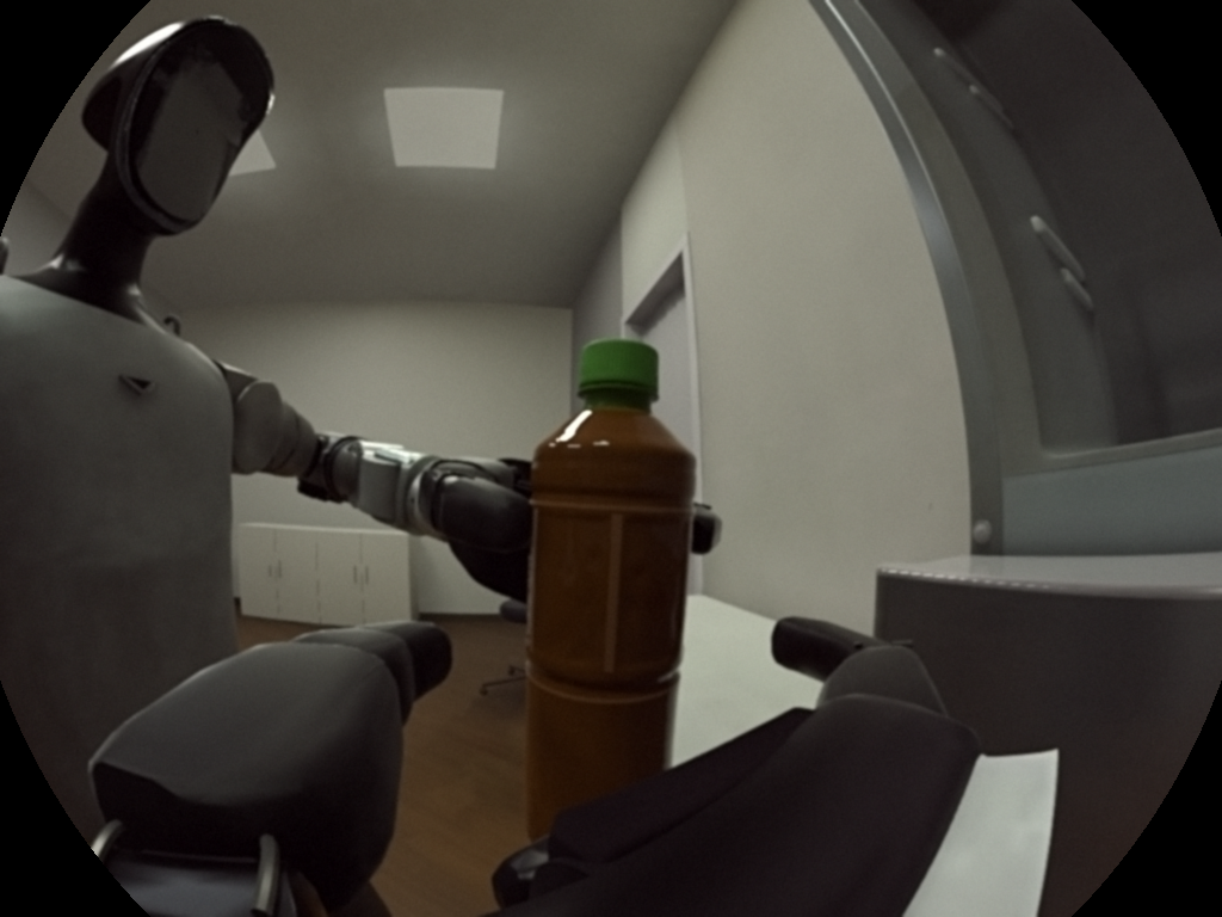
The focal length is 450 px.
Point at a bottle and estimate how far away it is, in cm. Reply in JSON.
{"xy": [629, 564], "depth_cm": 13.6}
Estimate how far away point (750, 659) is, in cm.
79.3
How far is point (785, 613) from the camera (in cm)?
105.4
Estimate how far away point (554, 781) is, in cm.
13.1
